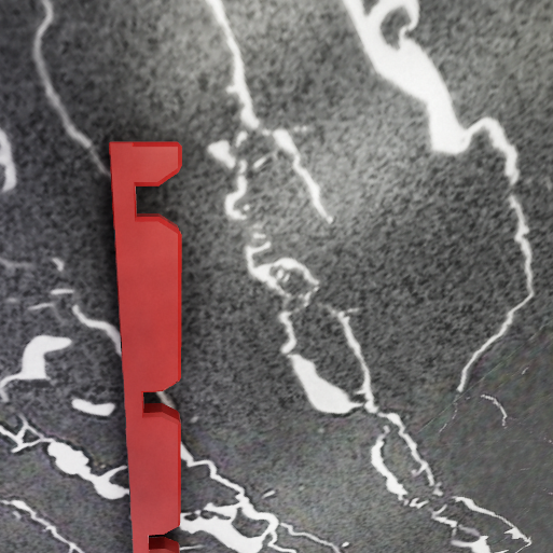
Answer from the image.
Q1. Say the depth of point column 465, row 334. [mm] Leave out the unit.
A1. 132

Q2. What is the depth value of point column 403, row 147? [mm] Leave out the unit.
A2. 109

Q3. Compute the norm of the vector from point column 112, row 351 to the red notched link at column 160, row 321. [mm] Leave out the unit.
A3. 18

Q4. How far is the red notched link at column 160, row 321 from where the picture was taken? [mm] Leave out the unit.
A4. 97

Q5. Depth reading at point column 334, row 258? [mm] Leave out the unit.
A5. 113

Q6. What's the range from the camera to point column 512, row 302? [mm] Leave out the unit.
A6. 133

Q7. What's the camera depth reading for point column 312, row 61? [mm] Leave out the unit.
A7. 97

Q8. Point column 133, row 44 — depth? [mm] Leave out the unit.
A8. 84

